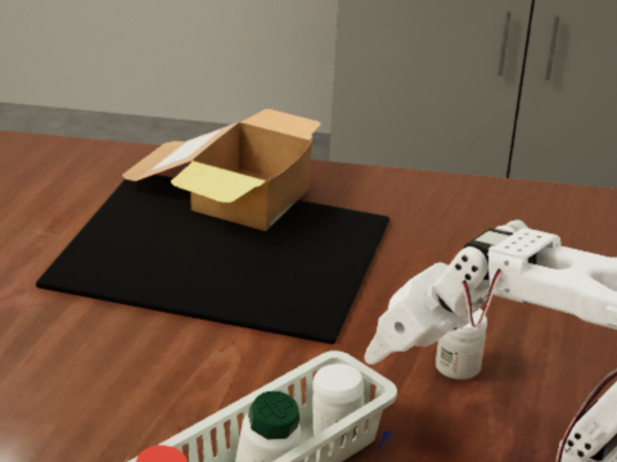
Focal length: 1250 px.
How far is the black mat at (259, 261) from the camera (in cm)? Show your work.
Real size ≈ 29.6 cm
Edges: (82, 227), (363, 281)
Size in the image = sqrt((363 - 82)^2 + (281 - 227)^2) = 286 px
Distance = focal length * real size / size in the image = 1250 * 29.6 / 286 = 129.4 cm
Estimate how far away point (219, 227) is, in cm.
130.4
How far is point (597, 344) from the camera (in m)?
1.20
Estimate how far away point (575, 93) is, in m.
2.66
